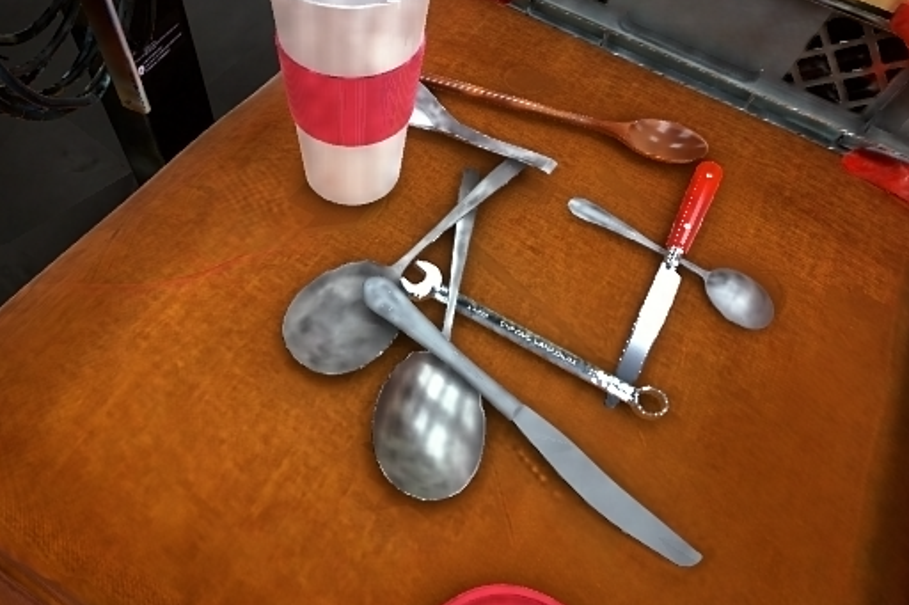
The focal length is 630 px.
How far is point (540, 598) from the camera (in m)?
0.284
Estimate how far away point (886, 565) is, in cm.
33.2
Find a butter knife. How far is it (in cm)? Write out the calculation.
Location: (673, 549)
Edges: (363, 281), (686, 566)
Size in the image = sqrt((686 - 363)**2 + (566 - 281)**2) = 431 px
Real size ~ 22.2 cm
Distance = focal length * real size / size in the image = 630 * 22.2 / 431 = 32.5 cm
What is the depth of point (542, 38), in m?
0.555
